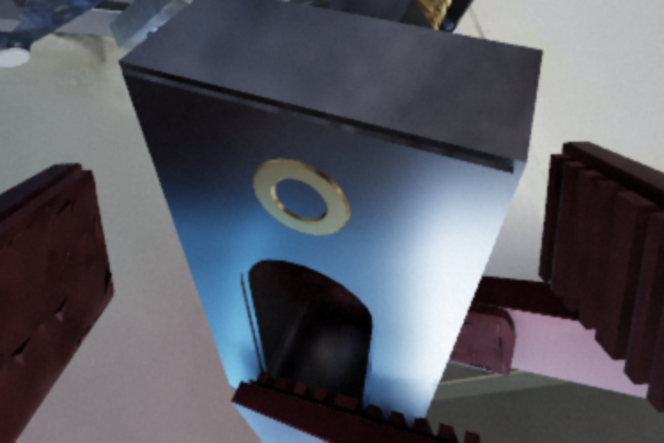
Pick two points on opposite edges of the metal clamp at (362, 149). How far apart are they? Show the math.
Actual span: about 5.0 cm
Edge pixels: (312, 5), (440, 374)
Apparent span = sqrt((440 - 312)^2 + (374 - 5)^2) = 391 px
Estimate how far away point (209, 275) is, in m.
0.074
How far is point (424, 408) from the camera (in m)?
0.079
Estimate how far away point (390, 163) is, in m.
0.044
